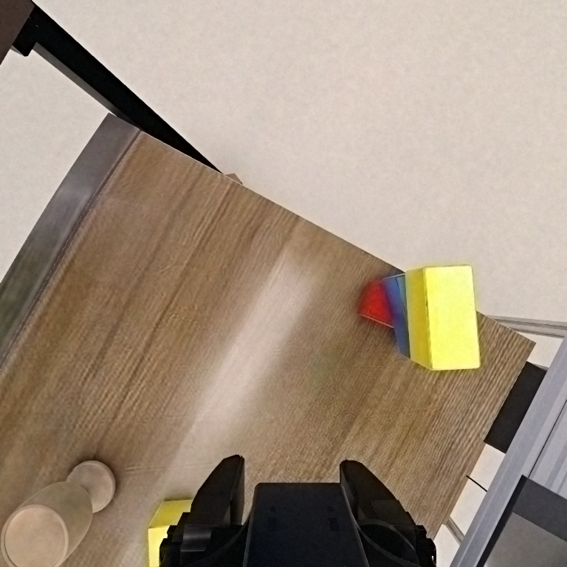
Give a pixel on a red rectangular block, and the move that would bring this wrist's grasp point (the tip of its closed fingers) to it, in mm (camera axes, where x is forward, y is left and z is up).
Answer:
(376,299), offset (75, -69, 91)

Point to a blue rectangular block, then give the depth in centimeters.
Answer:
[400,324], 20.9 centimeters

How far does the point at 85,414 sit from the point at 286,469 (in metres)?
0.18

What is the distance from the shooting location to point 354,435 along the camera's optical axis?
0.829 ft

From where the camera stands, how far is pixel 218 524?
4.10 inches

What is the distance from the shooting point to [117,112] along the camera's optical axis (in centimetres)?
25.5

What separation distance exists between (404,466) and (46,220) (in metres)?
0.39

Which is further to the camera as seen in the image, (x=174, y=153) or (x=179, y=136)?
(x=179, y=136)

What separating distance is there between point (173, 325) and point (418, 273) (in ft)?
0.67

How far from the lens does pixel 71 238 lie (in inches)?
10.28

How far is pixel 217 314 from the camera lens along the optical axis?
0.26 m

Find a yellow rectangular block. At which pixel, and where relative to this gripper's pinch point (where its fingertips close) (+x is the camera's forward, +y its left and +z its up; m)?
(441, 289), offset (0.017, -0.088, 0.100)

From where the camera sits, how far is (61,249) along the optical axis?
25.8cm

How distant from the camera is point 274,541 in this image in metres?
0.07

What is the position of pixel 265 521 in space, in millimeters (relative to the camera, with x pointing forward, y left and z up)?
(76, 5, -63)

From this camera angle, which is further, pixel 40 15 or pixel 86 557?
pixel 86 557

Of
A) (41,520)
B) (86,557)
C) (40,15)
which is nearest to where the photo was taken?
(40,15)

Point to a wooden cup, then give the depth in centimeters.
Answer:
(32, 540), 20.8 centimeters

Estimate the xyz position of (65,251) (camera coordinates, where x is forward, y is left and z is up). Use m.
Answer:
(0.261, 0.198, 0.029)

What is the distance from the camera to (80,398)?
10.06 inches

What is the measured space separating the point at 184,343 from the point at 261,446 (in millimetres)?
113
